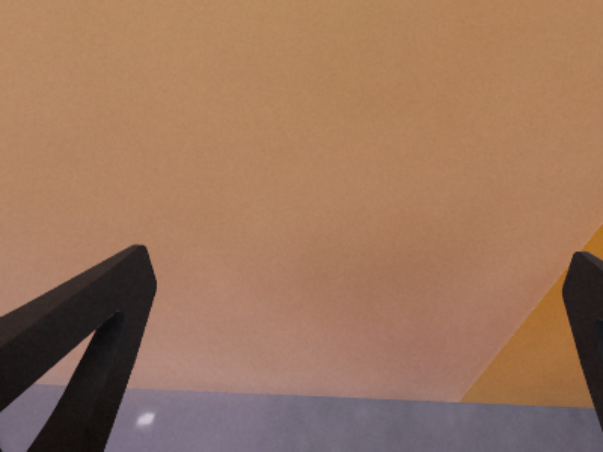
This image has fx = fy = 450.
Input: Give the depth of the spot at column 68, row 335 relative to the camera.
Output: The depth is 9.0 centimeters.
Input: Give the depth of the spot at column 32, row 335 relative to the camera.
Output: The depth is 8.2 centimeters.
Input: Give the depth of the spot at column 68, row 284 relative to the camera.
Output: The depth is 9.5 centimeters.
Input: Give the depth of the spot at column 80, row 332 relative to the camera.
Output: The depth is 9.4 centimeters.
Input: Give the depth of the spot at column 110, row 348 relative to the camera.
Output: The depth is 10.7 centimeters.
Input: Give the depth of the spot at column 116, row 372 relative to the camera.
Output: The depth is 10.8 centimeters.
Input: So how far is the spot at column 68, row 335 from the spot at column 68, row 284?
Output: ~1.0 centimeters
